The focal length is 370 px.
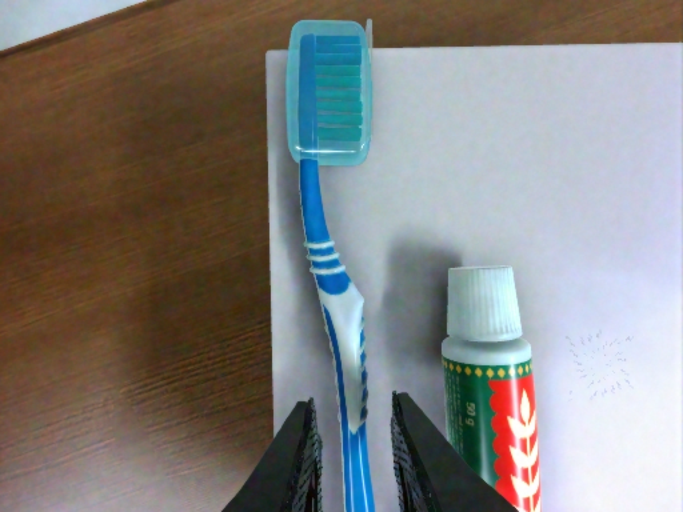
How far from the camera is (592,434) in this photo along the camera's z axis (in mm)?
107

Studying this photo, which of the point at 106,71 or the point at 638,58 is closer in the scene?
the point at 638,58

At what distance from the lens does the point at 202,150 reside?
0.662 ft

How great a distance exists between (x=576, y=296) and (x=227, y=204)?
0.17m

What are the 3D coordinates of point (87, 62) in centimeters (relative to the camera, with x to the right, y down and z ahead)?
(-13.8, -10.5, 20.2)

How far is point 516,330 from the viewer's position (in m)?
0.09

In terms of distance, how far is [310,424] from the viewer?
2.83 inches

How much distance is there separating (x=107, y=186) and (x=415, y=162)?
0.573ft

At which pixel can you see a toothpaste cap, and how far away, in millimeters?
(471, 291), 89 millimeters

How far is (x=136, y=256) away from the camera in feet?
0.66

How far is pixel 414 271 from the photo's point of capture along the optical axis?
10.7 centimetres

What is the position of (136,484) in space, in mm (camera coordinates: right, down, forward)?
(-108, 121, 198)

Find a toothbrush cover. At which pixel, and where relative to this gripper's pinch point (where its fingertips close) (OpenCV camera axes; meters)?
(330, 136), offset (-0.006, -0.068, 0.002)

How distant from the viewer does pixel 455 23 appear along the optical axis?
205 mm

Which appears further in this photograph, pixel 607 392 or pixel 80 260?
pixel 80 260

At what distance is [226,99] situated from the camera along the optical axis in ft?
0.67

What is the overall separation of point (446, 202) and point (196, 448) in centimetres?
18.3

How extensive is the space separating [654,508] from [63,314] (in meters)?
0.26
